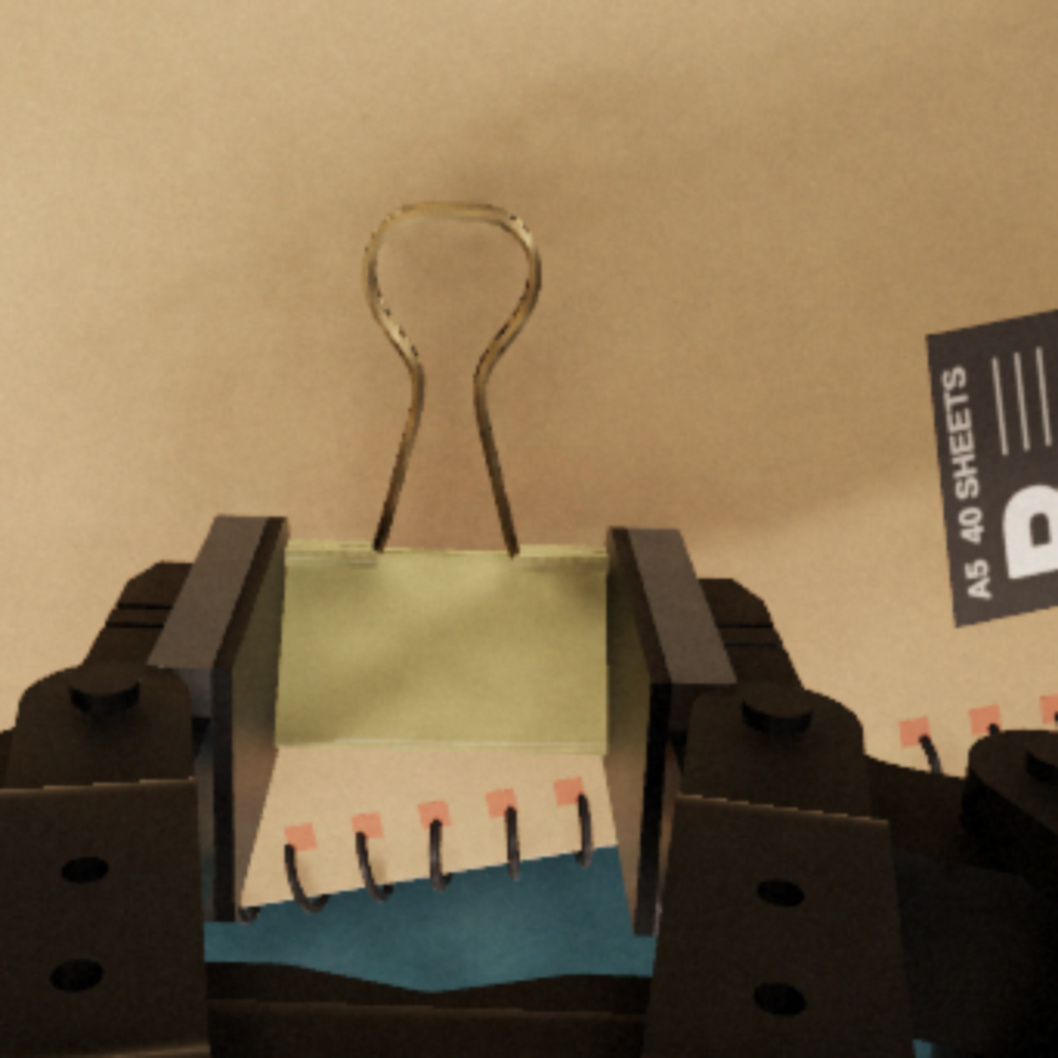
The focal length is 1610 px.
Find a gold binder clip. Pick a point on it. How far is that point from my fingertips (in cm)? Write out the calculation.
Where the fingertips would meet: at (444, 640), depth ≈ 15.4 cm
Gold binder clip: at (341, 682), depth ≈ 15.2 cm
Forward = object depth - fingertip depth = 15.2 - 15.4 = -0.2 cm
Right of the fingertips ≈ -1.0 cm
Down from the fingertips ≈ 0.4 cm
Total distance = √(forward² + right² + down²) = √((-0.2)² + (-1.0)² + 0.4²) = 1.1 cm
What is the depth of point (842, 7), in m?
0.171
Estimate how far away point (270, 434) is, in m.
0.186
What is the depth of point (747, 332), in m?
0.182
